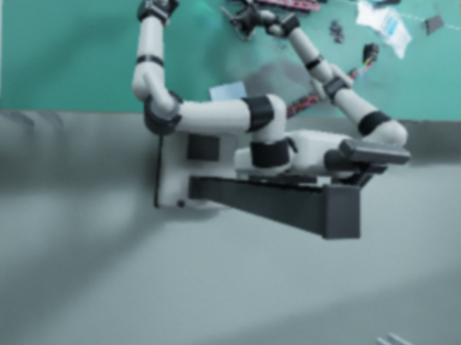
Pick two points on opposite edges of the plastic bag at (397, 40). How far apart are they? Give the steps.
Real span ≈ 23.0 cm
Edge pixels: (385, 17), (404, 54)
Apparent span = √((404 - 385)² + (54 - 17)²) = 42 px
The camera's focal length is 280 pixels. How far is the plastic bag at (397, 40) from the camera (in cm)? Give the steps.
Depth = focal length · real span / apparent span = 280 · 23.0 / 42 = 153.3 cm
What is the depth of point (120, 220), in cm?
161.4
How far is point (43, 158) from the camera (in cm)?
150.0
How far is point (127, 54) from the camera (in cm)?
96.5
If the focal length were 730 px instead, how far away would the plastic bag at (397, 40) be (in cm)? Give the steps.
Depth = focal length · real span / apparent span = 730 · 23.0 / 42 = 399.8 cm
